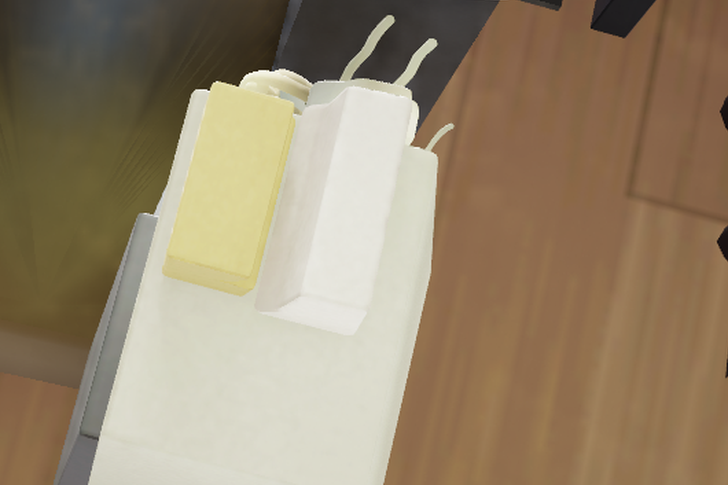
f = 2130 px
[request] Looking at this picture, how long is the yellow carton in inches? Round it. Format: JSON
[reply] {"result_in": 4}
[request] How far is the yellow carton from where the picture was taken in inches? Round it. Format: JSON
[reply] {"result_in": 44}
